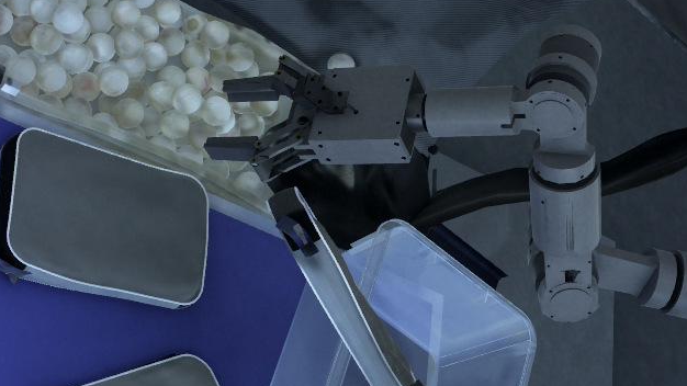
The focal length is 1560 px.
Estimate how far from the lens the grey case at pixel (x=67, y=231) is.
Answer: about 1.82 metres
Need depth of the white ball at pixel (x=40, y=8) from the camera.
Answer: about 1.95 metres
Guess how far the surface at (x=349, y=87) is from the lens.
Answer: about 1.52 metres
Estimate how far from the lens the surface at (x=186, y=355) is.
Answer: about 1.90 metres
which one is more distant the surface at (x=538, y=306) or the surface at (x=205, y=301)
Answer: the surface at (x=538, y=306)
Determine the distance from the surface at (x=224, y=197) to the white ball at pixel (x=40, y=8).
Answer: about 0.34 metres
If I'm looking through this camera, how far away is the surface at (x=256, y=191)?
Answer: about 2.09 metres
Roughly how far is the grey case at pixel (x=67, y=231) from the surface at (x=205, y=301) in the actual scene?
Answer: about 0.22 metres
